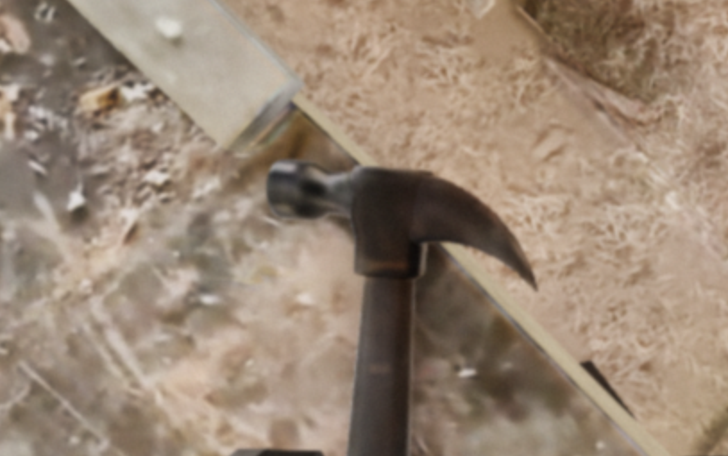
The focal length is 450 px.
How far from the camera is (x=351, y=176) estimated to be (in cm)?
21.1

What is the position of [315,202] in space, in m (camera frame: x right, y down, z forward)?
(-0.014, -0.010, 0.216)

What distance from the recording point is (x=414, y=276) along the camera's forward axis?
202mm

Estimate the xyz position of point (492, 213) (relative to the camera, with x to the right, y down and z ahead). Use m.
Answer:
(0.061, -0.006, 0.190)

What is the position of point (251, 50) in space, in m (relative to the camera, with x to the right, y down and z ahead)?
(-0.043, -0.082, 0.237)

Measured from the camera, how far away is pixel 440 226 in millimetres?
197

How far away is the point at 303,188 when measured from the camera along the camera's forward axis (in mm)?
214

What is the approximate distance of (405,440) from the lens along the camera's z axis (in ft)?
0.679

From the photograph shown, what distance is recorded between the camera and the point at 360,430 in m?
0.210

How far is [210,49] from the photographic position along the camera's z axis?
0.243 meters

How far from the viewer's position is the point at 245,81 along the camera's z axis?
0.781ft

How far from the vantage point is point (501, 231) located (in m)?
0.189
